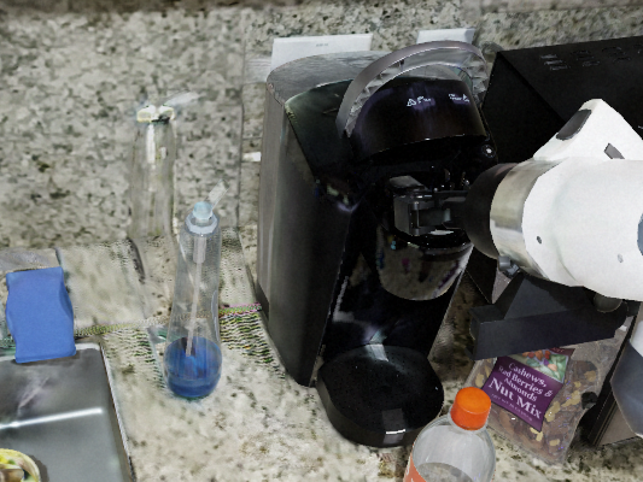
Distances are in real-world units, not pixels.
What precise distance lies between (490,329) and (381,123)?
0.228 m

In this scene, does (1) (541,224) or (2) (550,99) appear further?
(2) (550,99)

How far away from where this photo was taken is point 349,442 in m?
1.057

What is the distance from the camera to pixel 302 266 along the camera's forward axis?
39.42 inches

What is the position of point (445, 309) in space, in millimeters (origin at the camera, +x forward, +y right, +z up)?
(1077, 129, -71)

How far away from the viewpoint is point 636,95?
1.078 m

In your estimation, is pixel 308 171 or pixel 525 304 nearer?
pixel 525 304

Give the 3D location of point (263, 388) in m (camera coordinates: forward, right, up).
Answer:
(1.096, -0.061, -0.156)

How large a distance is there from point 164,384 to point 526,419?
373mm

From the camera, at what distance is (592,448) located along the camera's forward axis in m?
1.093

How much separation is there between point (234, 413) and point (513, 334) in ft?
1.328

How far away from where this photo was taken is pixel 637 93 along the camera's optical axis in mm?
1082

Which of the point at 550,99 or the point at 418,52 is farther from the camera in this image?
the point at 550,99

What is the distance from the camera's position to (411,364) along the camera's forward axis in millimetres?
1104

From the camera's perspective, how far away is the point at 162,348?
1120mm

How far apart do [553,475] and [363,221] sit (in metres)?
0.344

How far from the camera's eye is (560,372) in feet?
3.344
